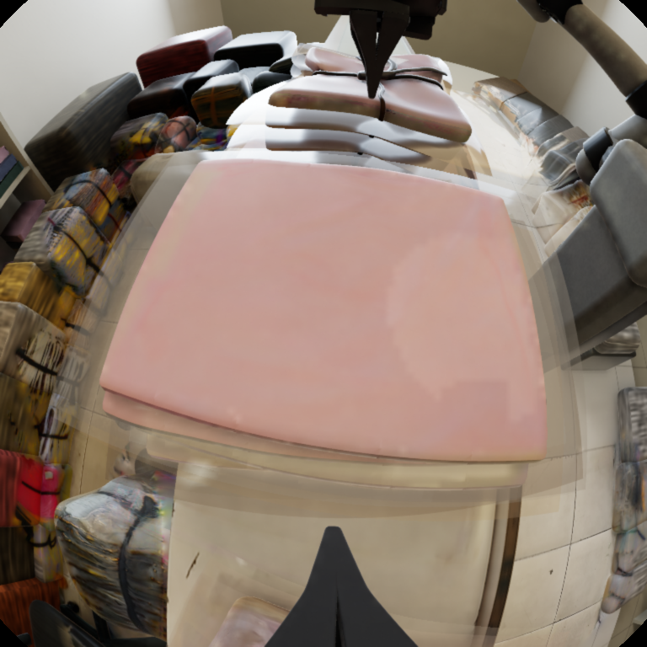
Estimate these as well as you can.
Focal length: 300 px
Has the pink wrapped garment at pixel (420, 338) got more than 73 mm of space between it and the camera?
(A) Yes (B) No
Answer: (A)
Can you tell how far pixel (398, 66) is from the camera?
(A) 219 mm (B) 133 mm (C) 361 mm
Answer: (C)
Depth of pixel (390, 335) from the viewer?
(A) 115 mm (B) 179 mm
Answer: (B)
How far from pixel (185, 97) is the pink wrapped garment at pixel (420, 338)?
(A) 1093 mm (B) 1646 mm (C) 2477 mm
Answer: (B)
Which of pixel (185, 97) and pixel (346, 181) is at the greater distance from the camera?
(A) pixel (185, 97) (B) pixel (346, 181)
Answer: (A)
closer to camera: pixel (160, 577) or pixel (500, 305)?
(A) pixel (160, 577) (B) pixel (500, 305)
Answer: (B)
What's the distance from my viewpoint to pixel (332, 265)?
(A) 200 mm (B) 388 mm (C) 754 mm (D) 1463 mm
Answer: (A)
